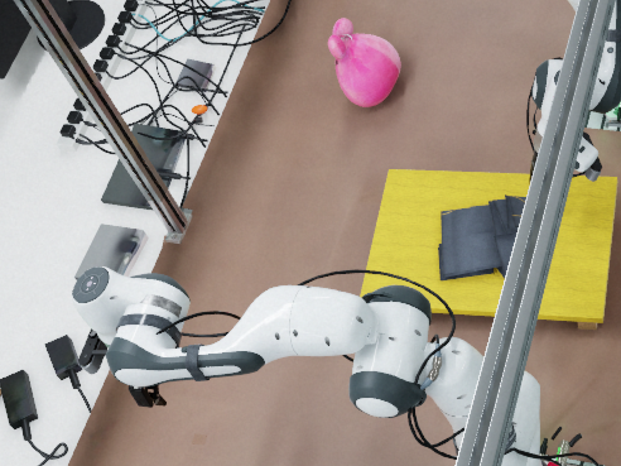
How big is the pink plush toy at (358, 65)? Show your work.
Real size ≈ 18.8 cm
Edge pixels: (329, 49), (393, 84)
Apparent size = sqrt((393 - 329)^2 + (84 - 49)^2) = 73 px
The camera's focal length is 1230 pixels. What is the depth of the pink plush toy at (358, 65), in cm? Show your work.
Distance from the camera = focal length * real size / apparent size = 1230 * 18.8 / 73 = 316.8 cm
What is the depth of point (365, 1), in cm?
332.5
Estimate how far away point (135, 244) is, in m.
2.96
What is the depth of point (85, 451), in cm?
269.8
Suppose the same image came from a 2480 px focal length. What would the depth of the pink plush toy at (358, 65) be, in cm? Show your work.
Distance from the camera = focal length * real size / apparent size = 2480 * 18.8 / 73 = 638.7 cm
